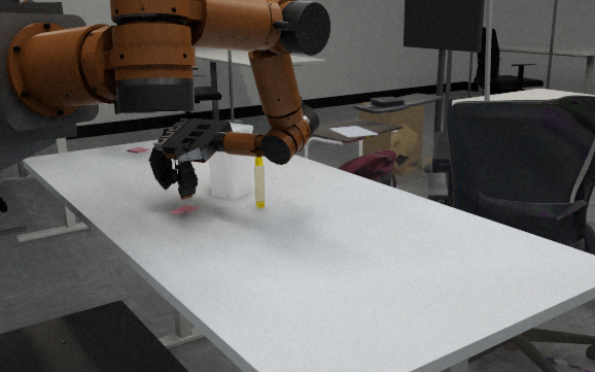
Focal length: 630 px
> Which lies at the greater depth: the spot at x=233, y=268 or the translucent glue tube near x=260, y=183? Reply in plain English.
Of the spot at x=233, y=268 and the translucent glue tube near x=260, y=183, the one farther from the camera is the translucent glue tube near x=260, y=183.
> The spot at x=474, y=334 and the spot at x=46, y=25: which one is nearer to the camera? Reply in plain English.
Comparing how far the spot at x=474, y=334 and the spot at x=46, y=25 are from the camera, the nearer is the spot at x=474, y=334.
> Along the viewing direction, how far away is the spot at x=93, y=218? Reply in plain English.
The camera sees the spot at x=93, y=218 at a depth of 1.515 m.
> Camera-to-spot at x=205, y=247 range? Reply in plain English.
The depth of the spot at x=205, y=247 is 1.327 m.
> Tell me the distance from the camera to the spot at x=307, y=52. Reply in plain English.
In camera coordinates, the spot at x=307, y=52 has a depth of 1.171 m.
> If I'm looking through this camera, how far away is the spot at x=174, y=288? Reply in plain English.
The spot at x=174, y=288 has a depth from the camera of 1.143 m.
